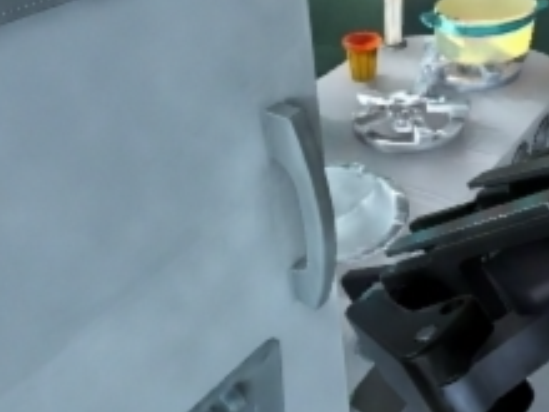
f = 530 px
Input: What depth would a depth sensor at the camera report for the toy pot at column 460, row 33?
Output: The distance from the camera to the toy pot at column 460, row 33 is 658mm.
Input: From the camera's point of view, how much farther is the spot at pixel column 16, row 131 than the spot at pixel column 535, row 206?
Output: The camera's distance to the spot at pixel column 16, row 131 is greater than its distance to the spot at pixel column 535, row 206 by 40mm.
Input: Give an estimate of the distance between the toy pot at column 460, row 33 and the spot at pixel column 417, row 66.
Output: The distance from the toy pot at column 460, row 33 to the spot at pixel column 417, row 66 is 107mm.
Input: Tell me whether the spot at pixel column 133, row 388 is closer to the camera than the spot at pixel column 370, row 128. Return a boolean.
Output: true
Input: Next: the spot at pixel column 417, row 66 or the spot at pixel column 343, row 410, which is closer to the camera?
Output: Depth-wise, of the spot at pixel column 417, row 66 and the spot at pixel column 343, row 410, the nearer is the spot at pixel column 343, row 410.
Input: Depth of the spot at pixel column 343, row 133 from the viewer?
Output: Relative to the camera, the spot at pixel column 343, row 133 sits at a depth of 642mm.
